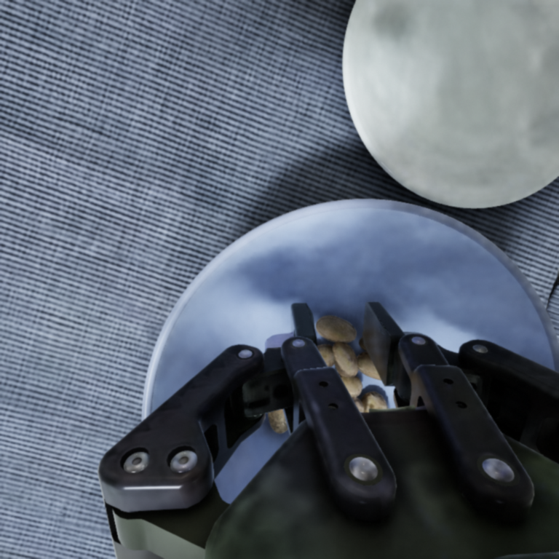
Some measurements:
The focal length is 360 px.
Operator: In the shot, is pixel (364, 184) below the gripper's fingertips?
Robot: no
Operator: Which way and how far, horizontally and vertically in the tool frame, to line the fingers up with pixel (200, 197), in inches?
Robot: 3 left, then 2 up
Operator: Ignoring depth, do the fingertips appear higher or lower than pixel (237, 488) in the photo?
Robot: higher
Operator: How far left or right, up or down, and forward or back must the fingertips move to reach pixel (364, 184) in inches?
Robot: 1 right, then 2 up, then 2 forward
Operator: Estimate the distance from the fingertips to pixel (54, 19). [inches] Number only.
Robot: 8
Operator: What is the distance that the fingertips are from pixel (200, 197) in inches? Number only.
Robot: 4
